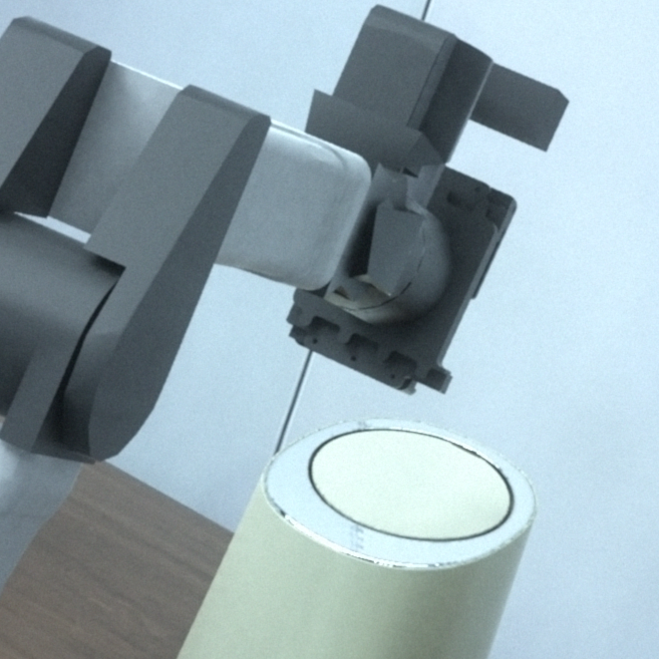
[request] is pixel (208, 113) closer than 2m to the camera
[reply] yes
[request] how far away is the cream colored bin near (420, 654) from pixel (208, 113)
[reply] approx. 0.54m
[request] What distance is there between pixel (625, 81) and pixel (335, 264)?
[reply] approx. 0.59m
